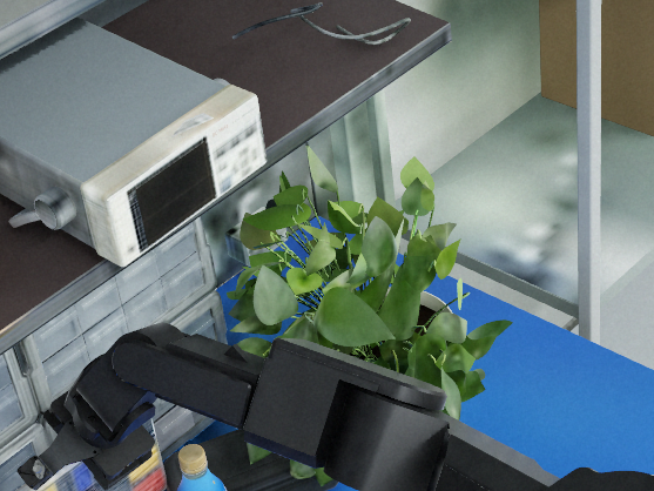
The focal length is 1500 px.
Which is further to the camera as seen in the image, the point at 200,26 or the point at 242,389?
the point at 200,26

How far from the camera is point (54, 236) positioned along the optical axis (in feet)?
4.98

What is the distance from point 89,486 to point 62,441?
142 mm

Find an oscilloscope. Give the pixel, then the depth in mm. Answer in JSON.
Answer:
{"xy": [148, 119], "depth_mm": 1498}

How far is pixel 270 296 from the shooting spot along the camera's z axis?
1705 mm

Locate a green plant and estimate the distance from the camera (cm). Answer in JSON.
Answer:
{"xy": [363, 329], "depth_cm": 168.2}

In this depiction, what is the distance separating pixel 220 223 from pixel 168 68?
566mm

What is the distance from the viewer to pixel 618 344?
2.91 metres

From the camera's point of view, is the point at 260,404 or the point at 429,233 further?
the point at 429,233

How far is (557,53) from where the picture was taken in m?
2.46

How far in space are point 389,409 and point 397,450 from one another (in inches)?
1.48

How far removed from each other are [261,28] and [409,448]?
643mm

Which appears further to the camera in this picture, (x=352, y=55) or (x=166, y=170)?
(x=352, y=55)

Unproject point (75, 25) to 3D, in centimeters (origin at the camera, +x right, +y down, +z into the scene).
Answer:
(-27.5, -24.1, 164.3)

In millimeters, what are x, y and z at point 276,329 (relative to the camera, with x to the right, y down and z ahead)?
(-60, 99, 1772)

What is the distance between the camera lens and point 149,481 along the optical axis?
1.75 metres

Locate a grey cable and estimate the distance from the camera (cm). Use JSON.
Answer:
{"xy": [349, 35], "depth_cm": 169.5}

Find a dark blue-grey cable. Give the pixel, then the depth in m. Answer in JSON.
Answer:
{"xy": [308, 9], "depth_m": 1.657}

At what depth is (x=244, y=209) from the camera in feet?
7.02

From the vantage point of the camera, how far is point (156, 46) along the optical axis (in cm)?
177.8

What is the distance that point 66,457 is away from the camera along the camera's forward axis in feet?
5.06
